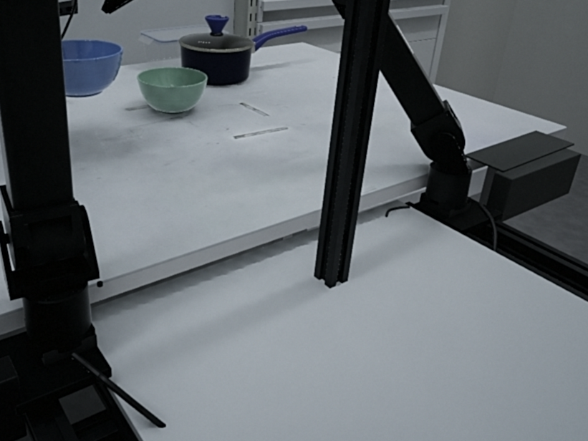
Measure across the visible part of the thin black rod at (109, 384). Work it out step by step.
Actual span ~ 10.2 cm
Edges: (72, 354), (163, 427)
Span in the image = sqrt((163 - 72)**2 + (427 - 354)**2) = 117 px
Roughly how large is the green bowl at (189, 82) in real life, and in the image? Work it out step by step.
Actual span ~ 11.5 cm
Edges: (140, 90), (203, 90)
Span in the image = 203 - 140 = 63 px
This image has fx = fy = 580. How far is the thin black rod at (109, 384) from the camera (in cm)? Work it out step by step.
Depth = focal length * actual span / span in the image = 580 * 10.2 / 117 = 50.6 cm
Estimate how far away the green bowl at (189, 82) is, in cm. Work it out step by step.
Depth = focal length * actual span / span in the image = 580 * 11.5 / 63 = 105.9 cm
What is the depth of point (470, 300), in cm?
68.4
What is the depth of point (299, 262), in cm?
74.2
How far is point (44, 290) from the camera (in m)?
0.521
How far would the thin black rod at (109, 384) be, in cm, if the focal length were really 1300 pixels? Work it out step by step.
Depth = focal length * actual span / span in the image = 1300 * 10.2 / 117 = 113.3 cm
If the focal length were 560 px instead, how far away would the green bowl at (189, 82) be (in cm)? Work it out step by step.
Depth = focal length * actual span / span in the image = 560 * 11.5 / 63 = 102.2 cm
